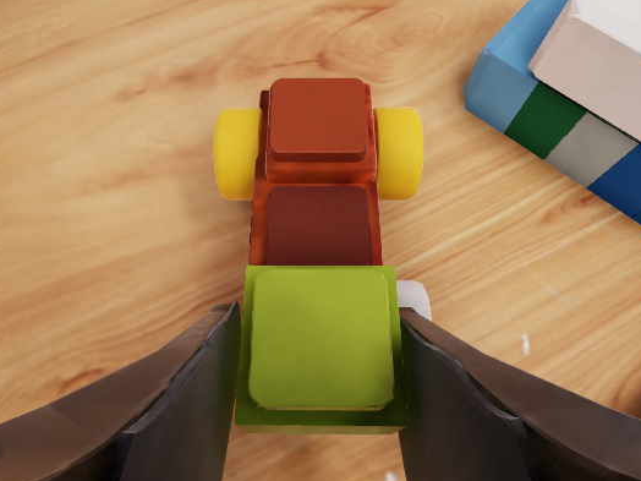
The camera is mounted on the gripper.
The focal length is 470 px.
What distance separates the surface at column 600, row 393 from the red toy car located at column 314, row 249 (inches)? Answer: 4.5 in
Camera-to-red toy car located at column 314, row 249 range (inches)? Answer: 4.6 in
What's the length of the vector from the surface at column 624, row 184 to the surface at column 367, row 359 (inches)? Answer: 5.6 in
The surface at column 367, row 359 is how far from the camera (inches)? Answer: 3.4 in
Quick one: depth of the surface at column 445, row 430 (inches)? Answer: 2.9 in
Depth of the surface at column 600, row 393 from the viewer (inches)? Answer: 6.3 in
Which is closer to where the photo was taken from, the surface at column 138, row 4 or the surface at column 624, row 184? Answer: the surface at column 624, row 184
